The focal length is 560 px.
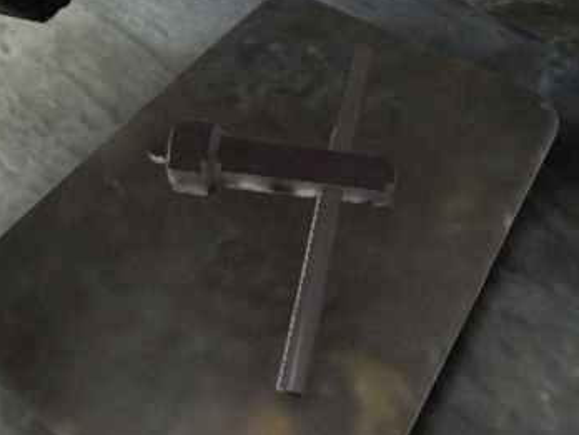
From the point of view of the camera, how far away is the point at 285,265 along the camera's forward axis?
0.080 m

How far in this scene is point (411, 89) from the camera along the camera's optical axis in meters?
0.097

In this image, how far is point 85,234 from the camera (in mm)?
83

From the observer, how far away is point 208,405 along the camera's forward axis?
72 millimetres

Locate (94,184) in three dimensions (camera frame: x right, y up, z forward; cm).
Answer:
(-3.1, 0.6, 8.7)

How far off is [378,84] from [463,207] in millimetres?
27

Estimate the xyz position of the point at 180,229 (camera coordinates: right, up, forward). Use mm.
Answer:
(-16, -1, 83)

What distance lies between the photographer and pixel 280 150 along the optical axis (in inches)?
3.09

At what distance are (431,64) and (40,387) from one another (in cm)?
8.0

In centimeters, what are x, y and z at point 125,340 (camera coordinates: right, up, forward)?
(-2.1, -1.5, 7.5)

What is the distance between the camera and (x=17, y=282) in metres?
0.079

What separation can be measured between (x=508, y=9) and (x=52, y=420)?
0.307m

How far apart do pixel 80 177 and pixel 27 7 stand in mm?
37

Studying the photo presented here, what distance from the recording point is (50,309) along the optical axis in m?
0.077

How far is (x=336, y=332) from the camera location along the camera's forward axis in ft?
0.248

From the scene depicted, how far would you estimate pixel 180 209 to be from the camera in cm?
8.5

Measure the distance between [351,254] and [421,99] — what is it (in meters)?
0.033

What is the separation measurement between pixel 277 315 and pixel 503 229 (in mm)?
35
